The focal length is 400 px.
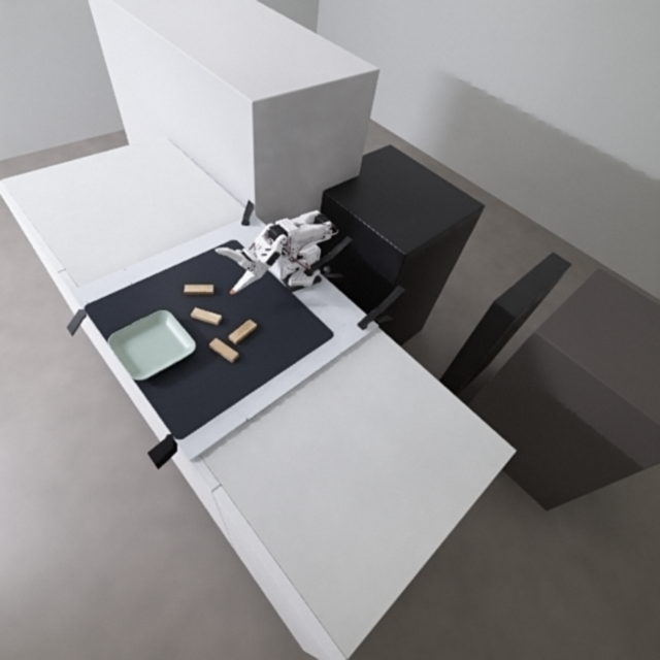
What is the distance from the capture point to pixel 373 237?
123.3 centimetres

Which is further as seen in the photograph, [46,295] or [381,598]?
[46,295]

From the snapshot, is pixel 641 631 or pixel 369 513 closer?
pixel 369 513

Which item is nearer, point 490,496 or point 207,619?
point 207,619

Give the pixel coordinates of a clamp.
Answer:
[392,297]

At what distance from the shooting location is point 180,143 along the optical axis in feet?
4.255

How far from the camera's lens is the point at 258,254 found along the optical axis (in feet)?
2.813

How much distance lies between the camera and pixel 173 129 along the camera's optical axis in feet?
4.214

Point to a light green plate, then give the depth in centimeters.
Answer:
[158,336], 85.4 centimeters

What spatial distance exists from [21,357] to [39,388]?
0.180 meters

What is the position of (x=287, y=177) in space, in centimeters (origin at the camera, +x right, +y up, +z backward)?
(-12.3, 43.8, -115.2)

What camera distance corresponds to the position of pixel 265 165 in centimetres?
106.5

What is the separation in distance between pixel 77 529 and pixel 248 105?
1.352 m

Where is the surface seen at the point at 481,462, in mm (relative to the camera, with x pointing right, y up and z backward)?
(299, -262, -791)

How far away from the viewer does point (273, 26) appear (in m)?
1.215

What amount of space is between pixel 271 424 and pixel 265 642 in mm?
822

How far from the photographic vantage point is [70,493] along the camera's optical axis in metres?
1.331

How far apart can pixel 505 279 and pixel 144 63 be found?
1.928 meters

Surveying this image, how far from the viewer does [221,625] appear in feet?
3.854
